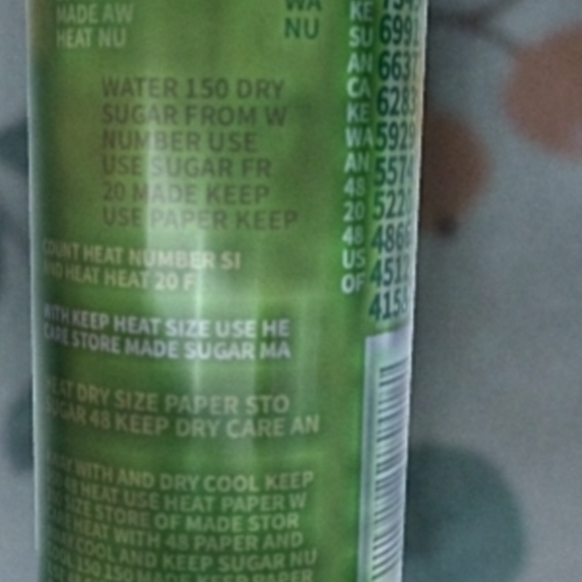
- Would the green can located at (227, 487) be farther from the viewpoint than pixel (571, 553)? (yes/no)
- No
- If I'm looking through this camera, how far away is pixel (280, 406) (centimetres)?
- 17.8 centimetres or so.
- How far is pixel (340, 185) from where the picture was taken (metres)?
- 0.177 metres or so.
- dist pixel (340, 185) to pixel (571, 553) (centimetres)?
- About 9.1 centimetres, straight-line.
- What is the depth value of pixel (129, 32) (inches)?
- Somewhere near 6.8 inches.
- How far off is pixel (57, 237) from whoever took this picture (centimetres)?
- Estimated at 18.4 centimetres.
